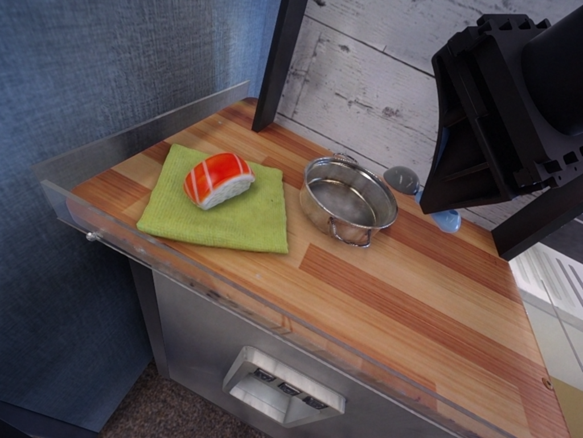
> From where this photo was taken, how far away is the green folded cloth at [237, 218], in cm? No need to be exact.
20 cm.
> In this picture, how far from the camera is the silver metal vessel at [362, 207], in cm? No need to be exact.
27 cm.
> In this image, which is closer: point [13, 145] or point [23, 234]?
Point [13, 145].
> Is it point [309, 168] or point [282, 86] that's closer to the camera?
Point [309, 168].
> Which is at a greater distance from the camera, point [473, 351] or point [76, 23]?
Point [473, 351].
